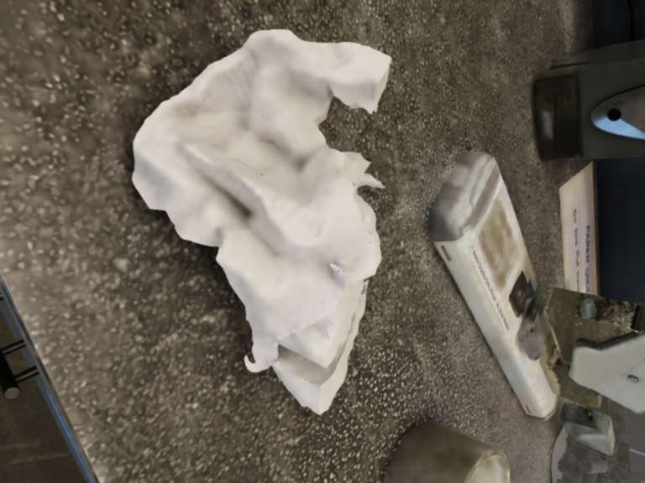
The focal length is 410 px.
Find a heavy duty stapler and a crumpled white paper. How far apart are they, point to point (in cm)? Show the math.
Heavy duty stapler: pixel (533, 336), depth ≈ 33.8 cm
Crumpled white paper: pixel (191, 158), depth ≈ 12.7 cm
Offset across the image ≈ 23.8 cm
Depth offset = 33.8 - 12.7 = 21.1 cm
Total distance = sqrt(offset across the image^2 + depth offset^2) = sqrt(23.8^2 + 21.1^2) = 31.8 cm
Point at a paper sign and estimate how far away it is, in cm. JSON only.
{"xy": [577, 250], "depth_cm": 50.8}
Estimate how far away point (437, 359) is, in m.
0.30
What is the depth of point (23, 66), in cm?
12.8
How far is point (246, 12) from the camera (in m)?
0.18
